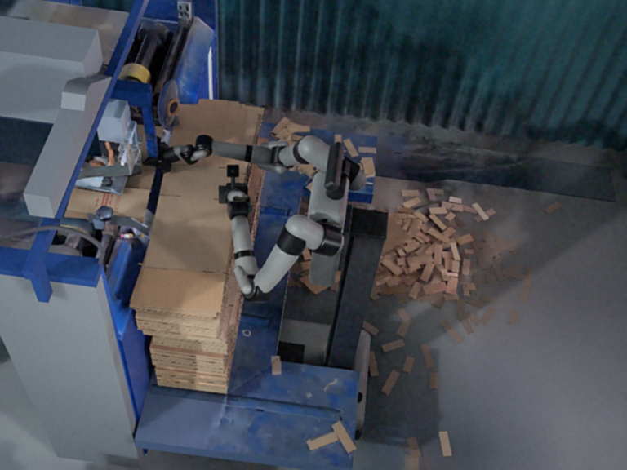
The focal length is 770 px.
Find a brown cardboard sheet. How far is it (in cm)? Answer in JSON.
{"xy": [216, 321], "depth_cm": 251.4}
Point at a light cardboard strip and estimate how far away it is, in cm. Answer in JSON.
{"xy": [343, 437], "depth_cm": 297.1}
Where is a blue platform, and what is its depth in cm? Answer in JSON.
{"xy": [263, 417], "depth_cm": 300.7}
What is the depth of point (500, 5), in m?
3.906
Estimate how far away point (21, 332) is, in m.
2.389
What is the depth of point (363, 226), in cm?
251.6
